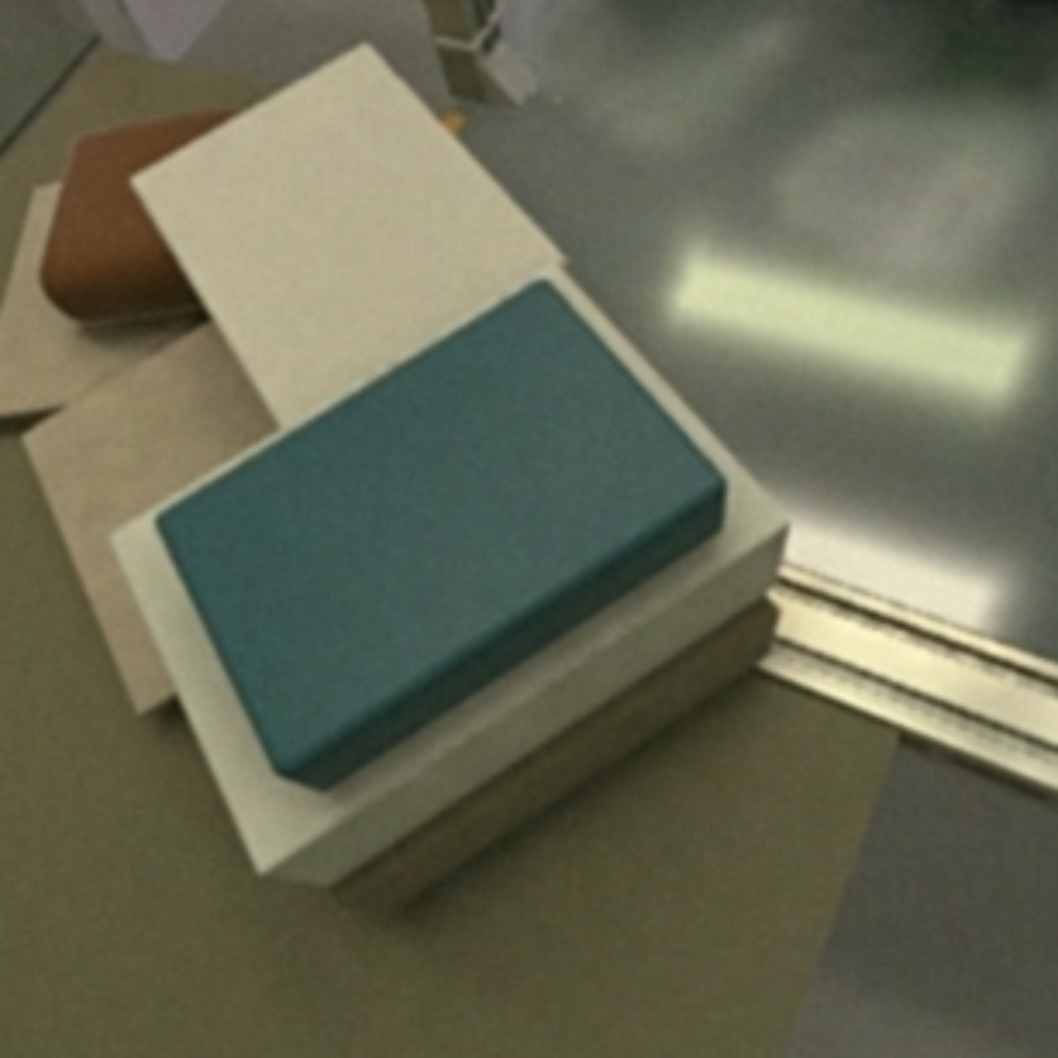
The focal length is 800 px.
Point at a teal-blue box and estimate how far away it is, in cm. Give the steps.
Location: (491, 449)
Edges: (224, 665), (643, 388)
Apparent size = √((643 − 224)² + (665 − 388)²) = 502 px
Physical size ≈ 16.5 cm
Depth = focal length × physical size ÷ apparent size = 800 × 16.5 ÷ 502 = 26.3 cm
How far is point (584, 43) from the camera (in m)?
0.558
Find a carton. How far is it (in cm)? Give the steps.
Location: (628, 718)
Edges: (344, 909), (782, 616)
Apparent size = √((782 − 344)² + (909 − 616)²) = 527 px
Physical size ≈ 21.4 cm
Depth = focal length × physical size ÷ apparent size = 800 × 21.4 ÷ 527 = 32.5 cm
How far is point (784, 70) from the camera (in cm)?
51.9
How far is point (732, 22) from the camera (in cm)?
54.3
